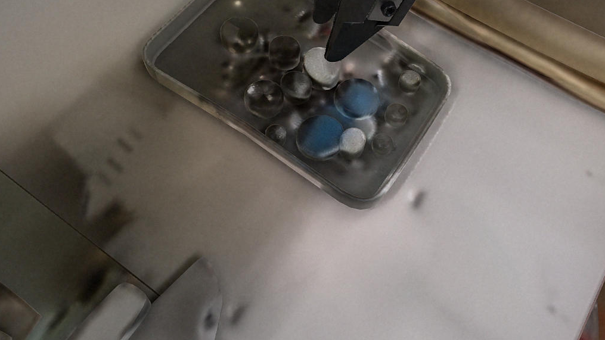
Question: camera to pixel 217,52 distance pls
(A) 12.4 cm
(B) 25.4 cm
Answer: B

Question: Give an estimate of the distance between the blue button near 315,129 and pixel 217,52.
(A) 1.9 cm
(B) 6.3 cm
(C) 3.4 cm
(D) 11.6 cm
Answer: B

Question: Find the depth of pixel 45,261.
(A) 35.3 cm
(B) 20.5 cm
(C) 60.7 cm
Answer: B

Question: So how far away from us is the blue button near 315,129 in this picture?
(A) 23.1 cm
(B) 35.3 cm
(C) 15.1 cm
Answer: A

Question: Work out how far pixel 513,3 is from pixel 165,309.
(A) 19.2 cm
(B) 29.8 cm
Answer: A

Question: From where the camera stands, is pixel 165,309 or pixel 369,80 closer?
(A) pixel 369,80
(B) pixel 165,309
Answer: B

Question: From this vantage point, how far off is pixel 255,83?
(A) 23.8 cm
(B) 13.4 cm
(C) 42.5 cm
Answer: A

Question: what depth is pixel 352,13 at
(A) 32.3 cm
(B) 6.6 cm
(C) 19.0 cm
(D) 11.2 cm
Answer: C

